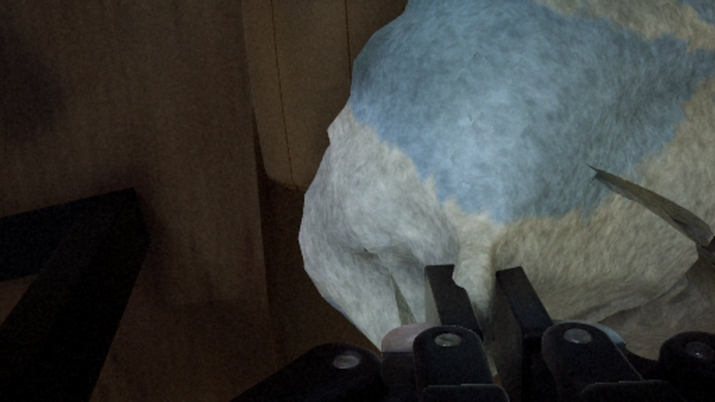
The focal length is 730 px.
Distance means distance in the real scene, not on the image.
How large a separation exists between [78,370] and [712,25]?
0.56m

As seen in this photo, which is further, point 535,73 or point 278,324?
point 278,324

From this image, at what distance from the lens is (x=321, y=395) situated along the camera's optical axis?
0.11 m

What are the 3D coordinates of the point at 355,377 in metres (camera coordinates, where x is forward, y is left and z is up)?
(0.116, 0.000, -0.028)

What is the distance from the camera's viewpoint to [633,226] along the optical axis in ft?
0.59

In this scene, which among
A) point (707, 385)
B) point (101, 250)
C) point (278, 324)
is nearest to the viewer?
point (707, 385)

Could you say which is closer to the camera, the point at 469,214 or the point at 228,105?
the point at 469,214

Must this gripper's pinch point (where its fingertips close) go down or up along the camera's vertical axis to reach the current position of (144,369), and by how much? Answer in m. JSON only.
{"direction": "down", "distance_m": 0.214}

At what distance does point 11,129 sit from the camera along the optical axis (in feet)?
3.00

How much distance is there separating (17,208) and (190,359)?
0.31 meters

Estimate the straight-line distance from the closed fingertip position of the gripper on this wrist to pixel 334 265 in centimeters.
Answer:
4.7

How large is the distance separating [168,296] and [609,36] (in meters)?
0.91

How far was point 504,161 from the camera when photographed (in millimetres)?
167

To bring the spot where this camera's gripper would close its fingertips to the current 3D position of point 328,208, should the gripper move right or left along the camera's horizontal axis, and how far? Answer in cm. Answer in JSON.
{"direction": "left", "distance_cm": 3.4}

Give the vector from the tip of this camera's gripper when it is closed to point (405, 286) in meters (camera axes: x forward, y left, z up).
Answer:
(0.017, 0.014, 0.001)

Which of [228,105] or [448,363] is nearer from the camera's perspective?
[448,363]

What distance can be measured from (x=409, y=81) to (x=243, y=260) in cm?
85.4

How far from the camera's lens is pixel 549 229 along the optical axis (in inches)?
6.66

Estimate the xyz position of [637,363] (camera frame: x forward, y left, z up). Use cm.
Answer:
(12.7, -4.9, -2.8)

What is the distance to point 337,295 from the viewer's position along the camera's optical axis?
0.21m

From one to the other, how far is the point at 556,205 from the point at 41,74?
2.833 ft

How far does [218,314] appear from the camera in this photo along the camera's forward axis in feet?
3.38

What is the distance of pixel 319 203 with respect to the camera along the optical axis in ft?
0.69

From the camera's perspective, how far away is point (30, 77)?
0.90 metres

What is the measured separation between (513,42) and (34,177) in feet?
2.91

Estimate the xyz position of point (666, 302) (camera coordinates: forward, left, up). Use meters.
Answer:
(0.203, -0.086, -0.028)

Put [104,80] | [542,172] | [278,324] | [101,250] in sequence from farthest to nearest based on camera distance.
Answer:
[104,80] → [101,250] → [278,324] → [542,172]
